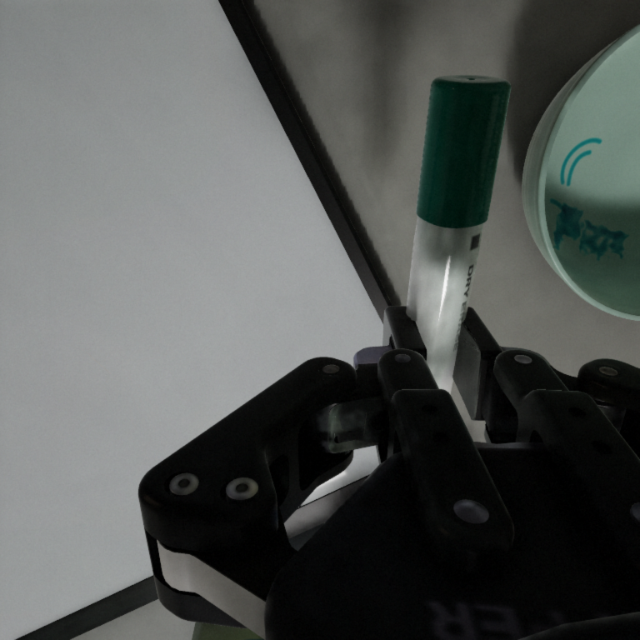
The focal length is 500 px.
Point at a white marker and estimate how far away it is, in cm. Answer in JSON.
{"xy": [454, 272], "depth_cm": 14.0}
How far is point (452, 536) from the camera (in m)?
0.07
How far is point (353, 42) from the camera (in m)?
0.28
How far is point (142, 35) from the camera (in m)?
0.26
